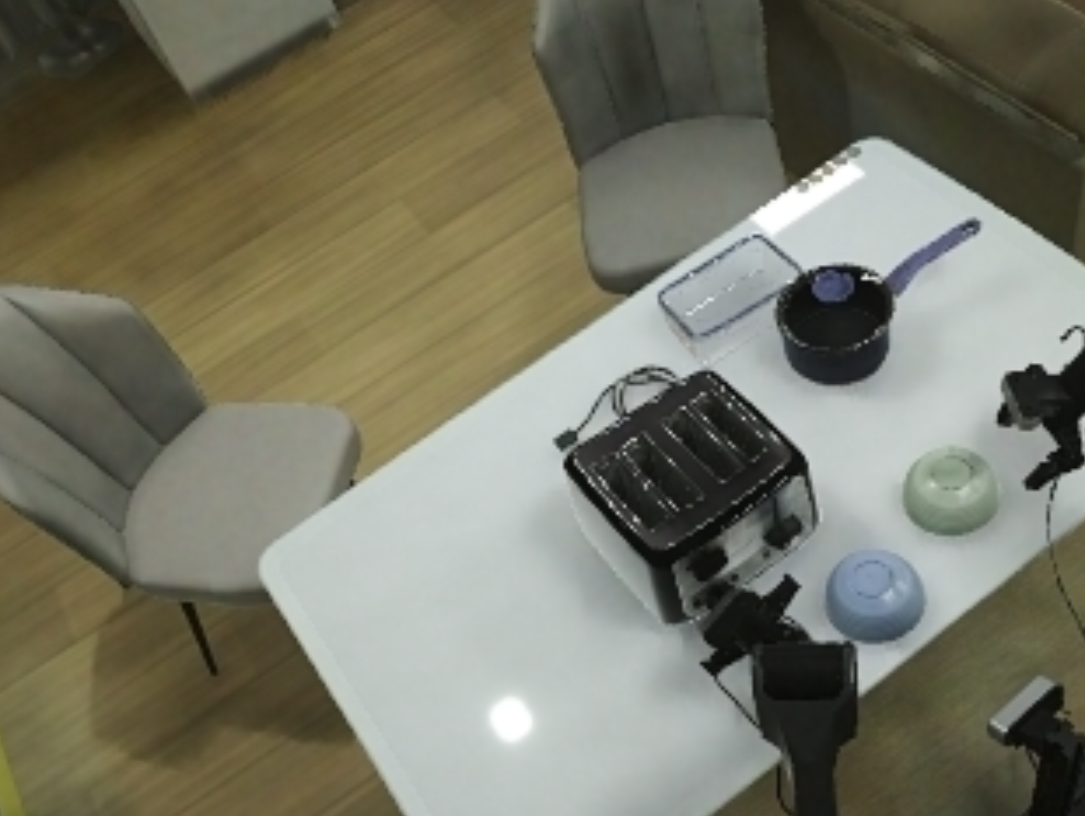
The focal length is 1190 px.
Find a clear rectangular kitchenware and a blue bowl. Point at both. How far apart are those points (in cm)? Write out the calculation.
Clear rectangular kitchenware: pixel (764, 274), depth ≈ 180.5 cm
Blue bowl: pixel (890, 607), depth ≈ 149.4 cm
Offset across the image ≈ 49.5 cm
Depth offset = 180.5 - 149.4 = 31.1 cm
Straight-line distance = √(offset across the image² + depth offset²) = √(49.5² + 31.1²) = 58.5 cm
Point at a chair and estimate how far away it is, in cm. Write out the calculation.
Pixel: (649, 47)
Opposite edges: (556, 108), (766, 53)
Size in the image = √((766 - 556)² + (108 - 53)²) = 217 px
Physical size ≈ 43.6 cm
Distance from the camera = focal length × physical size / size in the image = 1190 × 43.6 / 217 = 239.1 cm
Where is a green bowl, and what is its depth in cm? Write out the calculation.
Pixel: (932, 495)
Opposite edges: (899, 490), (1001, 490)
Size in the image = 1001 - 899 = 102 px
Physical size ≈ 12.9 cm
Distance from the camera = focal length × physical size / size in the image = 1190 × 12.9 / 102 = 150.5 cm
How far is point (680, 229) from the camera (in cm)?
239.5
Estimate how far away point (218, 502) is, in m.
2.271
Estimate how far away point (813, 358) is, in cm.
171.2
